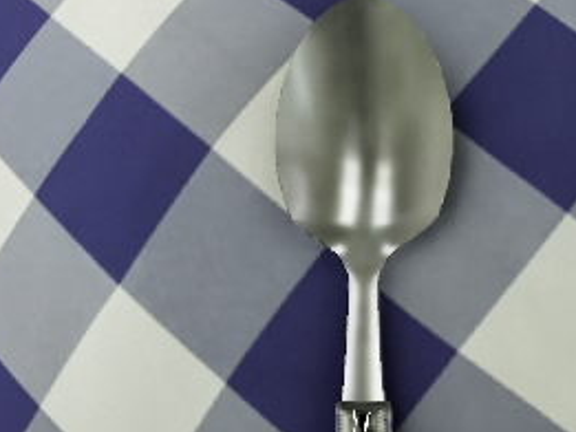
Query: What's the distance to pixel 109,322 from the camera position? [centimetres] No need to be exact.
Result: 15cm
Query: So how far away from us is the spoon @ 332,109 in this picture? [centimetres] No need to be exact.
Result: 14cm
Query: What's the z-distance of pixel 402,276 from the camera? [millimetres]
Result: 135mm
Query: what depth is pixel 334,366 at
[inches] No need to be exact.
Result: 5in
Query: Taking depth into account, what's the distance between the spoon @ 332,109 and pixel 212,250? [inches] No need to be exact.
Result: 2in
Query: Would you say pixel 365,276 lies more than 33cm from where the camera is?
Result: no
